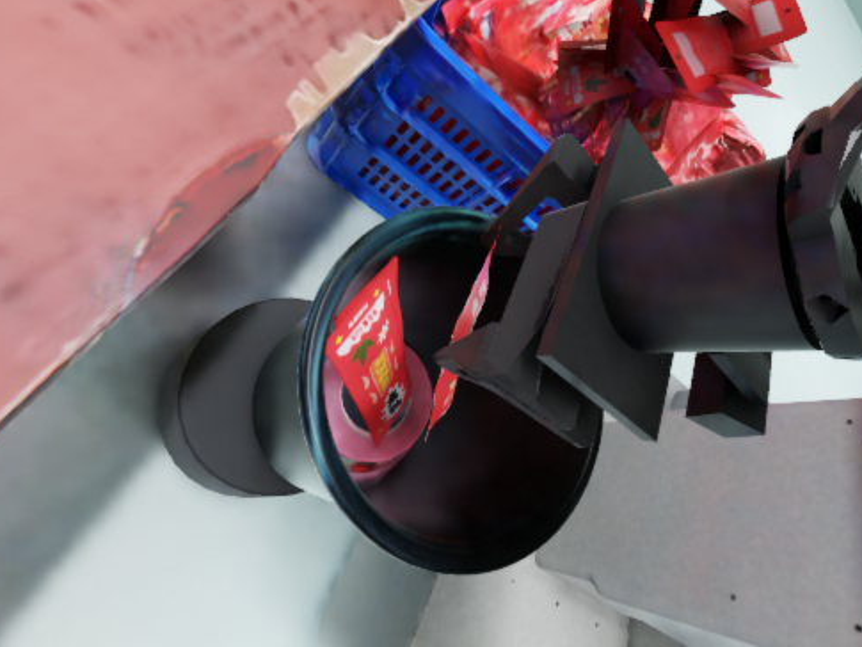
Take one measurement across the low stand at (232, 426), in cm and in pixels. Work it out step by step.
True span ~ 18.8 cm
Edges: (230, 495), (237, 309)
Span in the image = sqrt((237 - 230)**2 + (495 - 309)**2) = 186 px
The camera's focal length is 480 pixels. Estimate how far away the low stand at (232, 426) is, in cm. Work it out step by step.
Distance from the camera = focal length * true span / span in the image = 480 * 18.8 / 186 = 48.5 cm
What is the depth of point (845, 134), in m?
0.105
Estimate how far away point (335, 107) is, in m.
0.648
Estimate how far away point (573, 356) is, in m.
0.144
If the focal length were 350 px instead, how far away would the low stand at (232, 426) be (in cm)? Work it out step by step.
Distance from the camera = focal length * true span / span in the image = 350 * 18.8 / 186 = 35.4 cm
